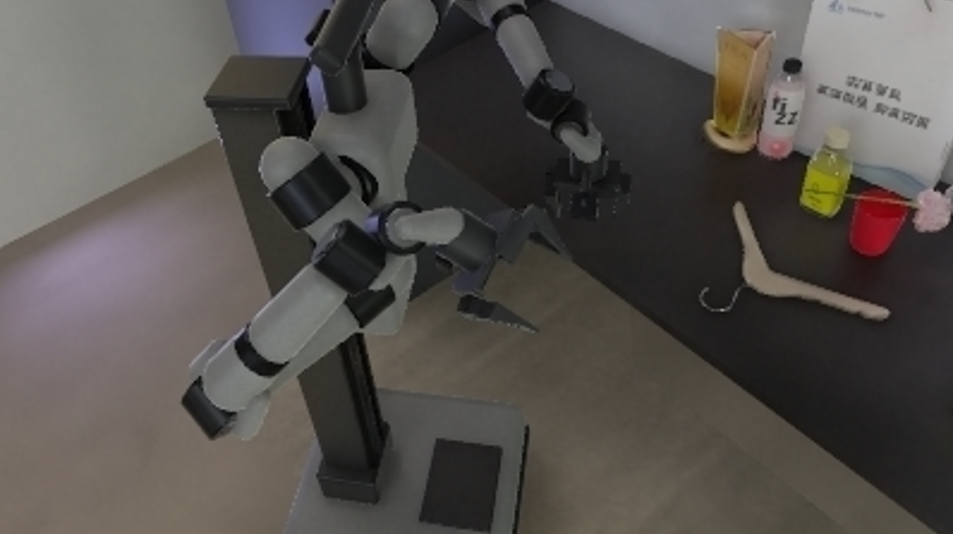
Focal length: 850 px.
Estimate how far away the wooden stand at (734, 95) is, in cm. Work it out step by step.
Real size ≈ 23.6 cm
Endpoints: (724, 153), (747, 28)
Apparent size = sqrt((747 - 724)^2 + (153 - 28)^2) = 127 px
Distance from the camera = focal length * real size / apparent size = 850 * 23.6 / 127 = 158.0 cm
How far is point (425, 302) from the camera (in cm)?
246.6
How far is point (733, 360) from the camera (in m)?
1.30
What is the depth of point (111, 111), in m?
2.91
